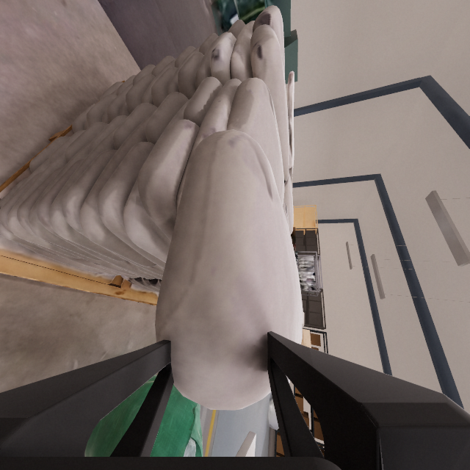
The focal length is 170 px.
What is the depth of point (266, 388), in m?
0.09
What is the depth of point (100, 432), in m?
0.65
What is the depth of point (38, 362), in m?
0.65
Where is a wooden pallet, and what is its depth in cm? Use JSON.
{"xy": [12, 269], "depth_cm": 52.6}
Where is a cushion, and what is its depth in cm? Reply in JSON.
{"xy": [229, 182], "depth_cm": 11.3}
